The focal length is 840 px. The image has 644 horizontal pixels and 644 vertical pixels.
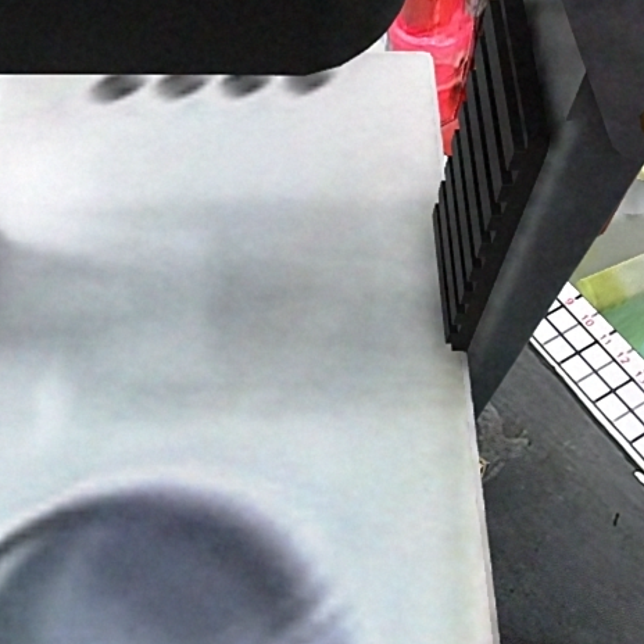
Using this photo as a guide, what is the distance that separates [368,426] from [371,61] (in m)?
0.062

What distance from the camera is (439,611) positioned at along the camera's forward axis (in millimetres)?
87

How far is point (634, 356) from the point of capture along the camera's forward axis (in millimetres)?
335

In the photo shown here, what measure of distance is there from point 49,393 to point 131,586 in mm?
27

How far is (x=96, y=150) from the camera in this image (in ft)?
0.398

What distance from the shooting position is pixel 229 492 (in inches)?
3.68

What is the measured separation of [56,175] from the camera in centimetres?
11.8

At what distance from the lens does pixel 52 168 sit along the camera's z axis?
11.9 cm

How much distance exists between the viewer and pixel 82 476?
0.093 meters

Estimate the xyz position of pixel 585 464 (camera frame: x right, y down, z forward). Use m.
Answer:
(0.095, 0.053, 0.307)

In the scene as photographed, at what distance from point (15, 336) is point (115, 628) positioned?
0.130ft

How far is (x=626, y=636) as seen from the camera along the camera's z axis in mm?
272

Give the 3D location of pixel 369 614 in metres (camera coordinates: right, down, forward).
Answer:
(0.005, 0.031, 0.087)

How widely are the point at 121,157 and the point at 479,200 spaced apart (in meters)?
0.054

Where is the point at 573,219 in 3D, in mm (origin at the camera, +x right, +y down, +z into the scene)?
(24, -9, 85)

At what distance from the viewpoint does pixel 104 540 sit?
0.089 m
